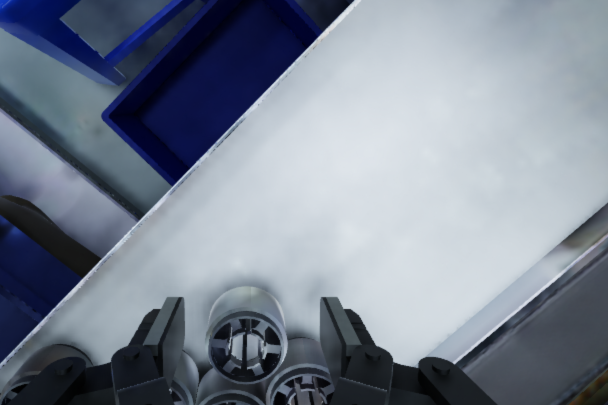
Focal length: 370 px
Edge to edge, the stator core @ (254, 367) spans 35 mm.
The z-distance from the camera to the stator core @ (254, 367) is 158 mm.
